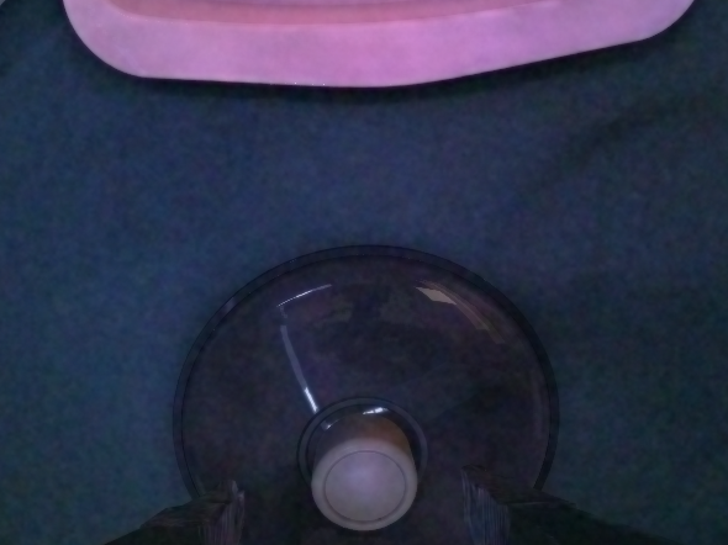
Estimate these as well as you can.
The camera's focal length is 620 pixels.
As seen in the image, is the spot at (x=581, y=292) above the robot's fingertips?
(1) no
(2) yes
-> 2
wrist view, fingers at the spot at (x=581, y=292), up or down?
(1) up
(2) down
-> 1
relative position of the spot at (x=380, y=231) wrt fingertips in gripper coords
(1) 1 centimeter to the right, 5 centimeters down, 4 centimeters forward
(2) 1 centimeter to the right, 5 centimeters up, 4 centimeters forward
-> 2
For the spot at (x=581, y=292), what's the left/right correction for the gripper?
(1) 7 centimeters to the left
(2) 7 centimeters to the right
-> 2
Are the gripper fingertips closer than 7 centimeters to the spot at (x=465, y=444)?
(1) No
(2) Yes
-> 2
